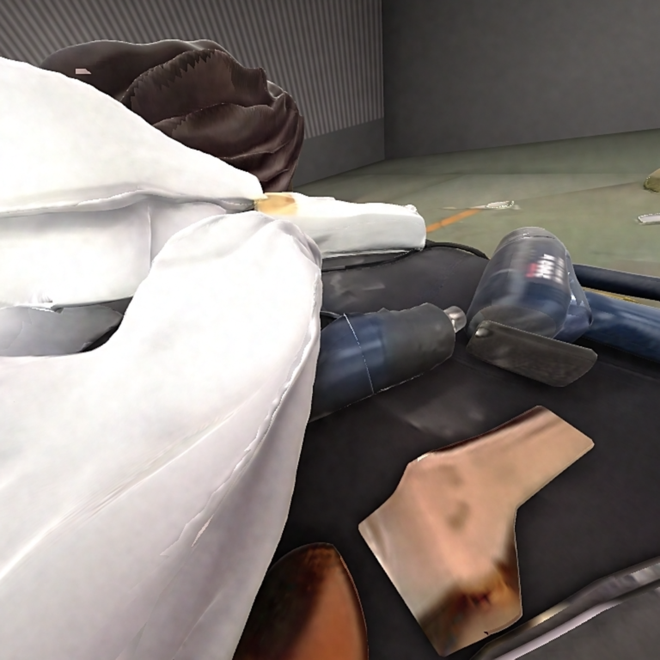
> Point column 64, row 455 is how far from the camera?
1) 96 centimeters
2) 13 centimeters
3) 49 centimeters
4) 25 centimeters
2) 13 centimeters
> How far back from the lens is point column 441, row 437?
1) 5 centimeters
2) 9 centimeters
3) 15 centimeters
3) 15 centimeters
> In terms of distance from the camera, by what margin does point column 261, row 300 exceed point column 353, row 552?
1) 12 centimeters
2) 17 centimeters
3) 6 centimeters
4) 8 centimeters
3) 6 centimeters
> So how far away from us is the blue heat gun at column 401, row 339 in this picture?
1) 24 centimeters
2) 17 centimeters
2) 17 centimeters
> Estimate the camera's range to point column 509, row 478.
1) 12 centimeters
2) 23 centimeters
1) 12 centimeters
